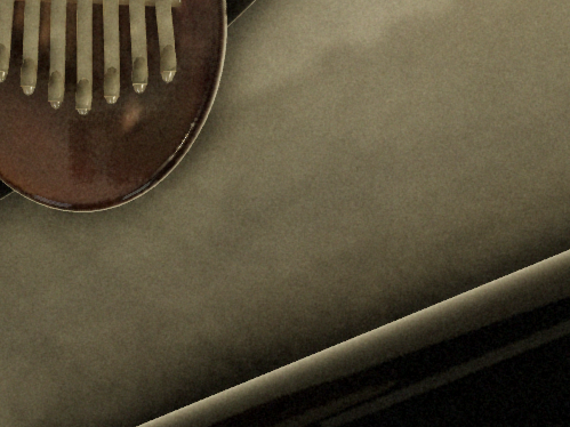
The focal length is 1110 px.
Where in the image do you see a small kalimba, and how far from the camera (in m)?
(49,15), 0.213 m

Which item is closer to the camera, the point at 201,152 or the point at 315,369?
the point at 315,369

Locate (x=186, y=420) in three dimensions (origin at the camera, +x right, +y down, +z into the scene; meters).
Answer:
(-0.018, 0.038, 0.203)

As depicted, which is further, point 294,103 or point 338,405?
point 294,103

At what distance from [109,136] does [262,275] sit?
0.050m

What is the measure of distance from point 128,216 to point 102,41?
0.149 feet

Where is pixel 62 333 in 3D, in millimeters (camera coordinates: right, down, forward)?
(-50, 27, 249)

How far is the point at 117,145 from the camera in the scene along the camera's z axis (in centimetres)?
21.8

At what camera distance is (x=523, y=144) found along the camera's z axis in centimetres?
24.2

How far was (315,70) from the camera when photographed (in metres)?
0.239

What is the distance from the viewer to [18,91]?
216mm

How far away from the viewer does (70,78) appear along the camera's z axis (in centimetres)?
21.6

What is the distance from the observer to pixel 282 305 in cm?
24.8

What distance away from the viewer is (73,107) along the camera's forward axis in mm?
217

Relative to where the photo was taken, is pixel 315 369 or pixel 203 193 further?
pixel 203 193

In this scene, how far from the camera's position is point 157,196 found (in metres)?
0.244

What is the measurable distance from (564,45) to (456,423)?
9.7 centimetres
